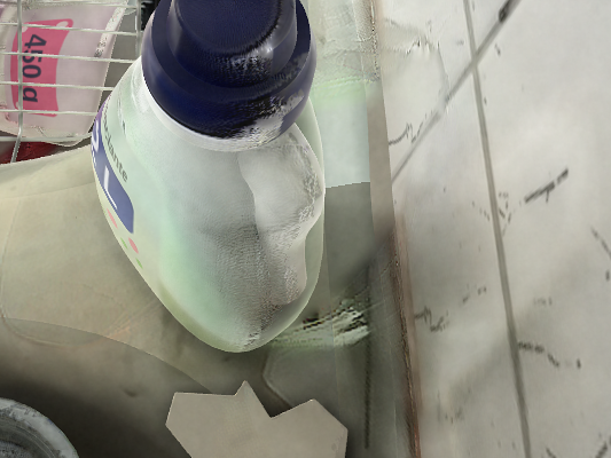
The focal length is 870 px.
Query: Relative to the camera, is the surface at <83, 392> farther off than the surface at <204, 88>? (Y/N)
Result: Y
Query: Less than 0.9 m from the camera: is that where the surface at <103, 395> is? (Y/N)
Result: Y
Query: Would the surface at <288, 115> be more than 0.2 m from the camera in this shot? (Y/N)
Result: Y
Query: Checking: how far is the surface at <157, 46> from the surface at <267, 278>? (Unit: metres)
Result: 0.114 m
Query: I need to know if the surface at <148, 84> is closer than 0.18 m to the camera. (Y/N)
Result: N
